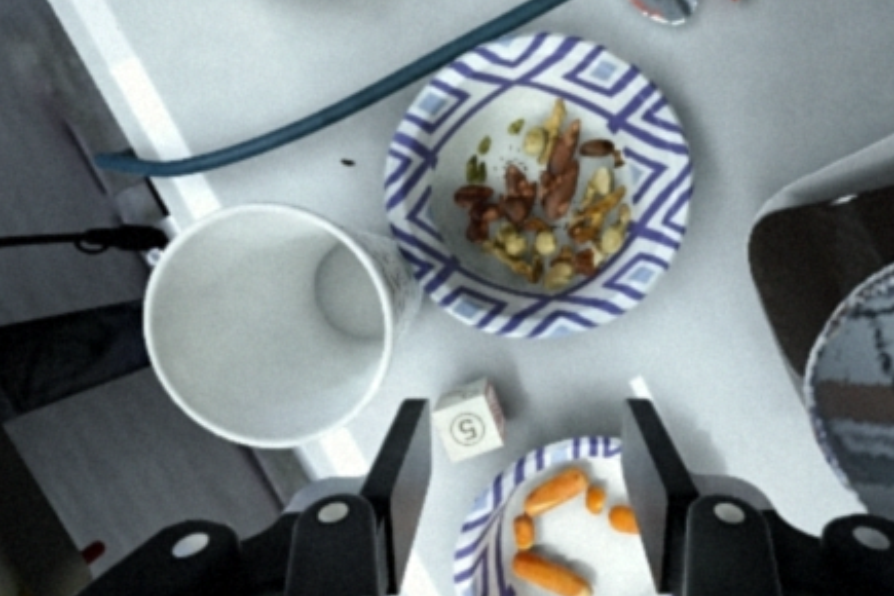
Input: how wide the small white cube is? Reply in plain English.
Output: Approximately 1.4 in.
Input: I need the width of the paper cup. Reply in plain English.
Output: My estimate is 3.5 in.
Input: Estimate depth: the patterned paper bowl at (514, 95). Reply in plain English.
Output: 10.8 in or so.
